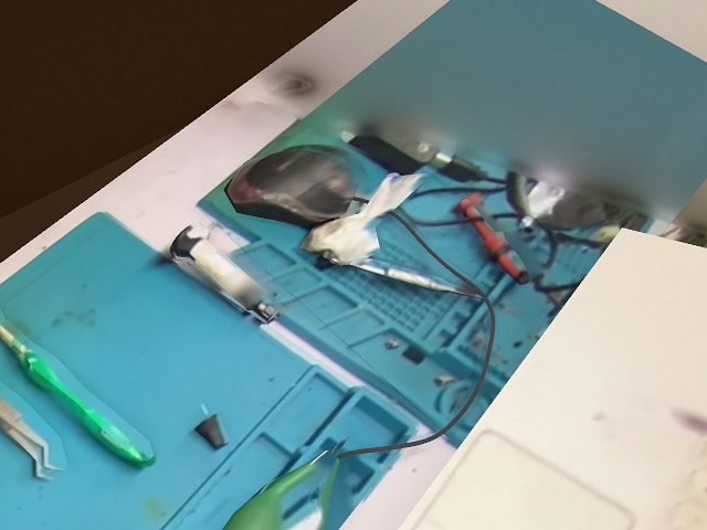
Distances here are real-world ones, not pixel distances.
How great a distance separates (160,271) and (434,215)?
0.23 meters

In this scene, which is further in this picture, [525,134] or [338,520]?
[525,134]

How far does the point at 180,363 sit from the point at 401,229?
215 mm

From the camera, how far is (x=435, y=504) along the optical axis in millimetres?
380

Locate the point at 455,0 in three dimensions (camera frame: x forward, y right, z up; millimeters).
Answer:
(921, 108, 280)

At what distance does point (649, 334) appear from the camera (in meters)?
0.45

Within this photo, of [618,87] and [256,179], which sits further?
[618,87]

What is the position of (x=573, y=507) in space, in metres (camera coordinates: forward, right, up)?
(0.385, 0.098, -0.108)

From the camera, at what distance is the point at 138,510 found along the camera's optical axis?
558 millimetres

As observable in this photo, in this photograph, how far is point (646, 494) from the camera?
392 millimetres

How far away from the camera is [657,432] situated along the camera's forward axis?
412mm

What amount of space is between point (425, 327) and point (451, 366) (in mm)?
37

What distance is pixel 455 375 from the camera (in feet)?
2.11

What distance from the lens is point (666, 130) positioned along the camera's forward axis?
0.83 meters

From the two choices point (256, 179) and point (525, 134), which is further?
point (525, 134)

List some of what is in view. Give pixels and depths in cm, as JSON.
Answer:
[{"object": "black mouse", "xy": [261, 191], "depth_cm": 69.2}, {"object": "curved steel tweezers", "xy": [6, 414], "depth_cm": 58.5}, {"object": "small white tube", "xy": [234, 284], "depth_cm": 65.4}, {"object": "green toothbrush", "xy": [126, 433], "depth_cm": 57.9}, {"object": "red test probe", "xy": [507, 260], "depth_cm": 69.4}, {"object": "white tissue", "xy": [323, 237], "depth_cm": 69.2}]

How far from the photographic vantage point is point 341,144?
2.539 ft

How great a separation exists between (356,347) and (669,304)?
0.25m
